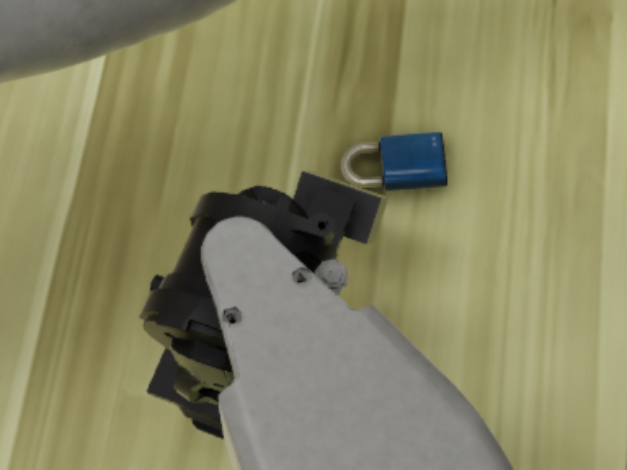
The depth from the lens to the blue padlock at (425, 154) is 858 millimetres.
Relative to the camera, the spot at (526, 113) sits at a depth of 883 millimetres.
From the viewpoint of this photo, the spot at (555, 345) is 816 millimetres away.
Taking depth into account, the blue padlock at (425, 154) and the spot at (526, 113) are 72 millimetres apart.
